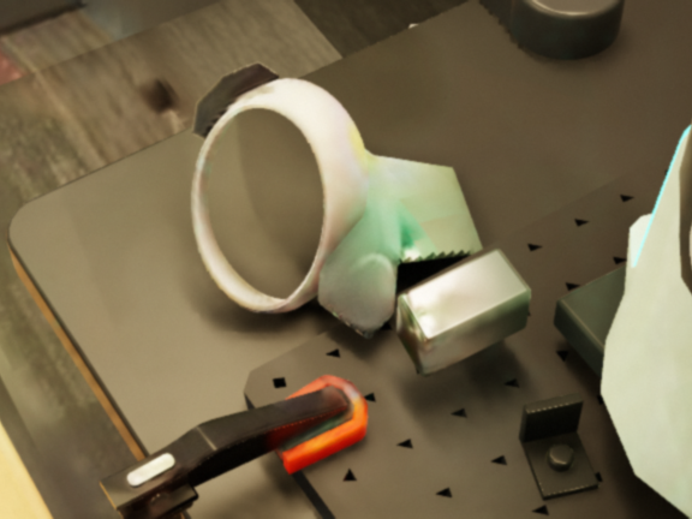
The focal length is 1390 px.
[INFO] point-to-point distance the surface at column 45, row 112–the surface at column 315, row 190 (cm): 125
[INFO] camera-to-surface at column 570, row 121 distance (cm): 66
[INFO] depth to the surface at column 45, row 112 (cm): 181
[INFO] depth of the surface at column 35, row 446 (cm): 149
[INFO] Euclidean distance the surface at column 35, row 446 to the surface at column 155, row 89 (cm): 56
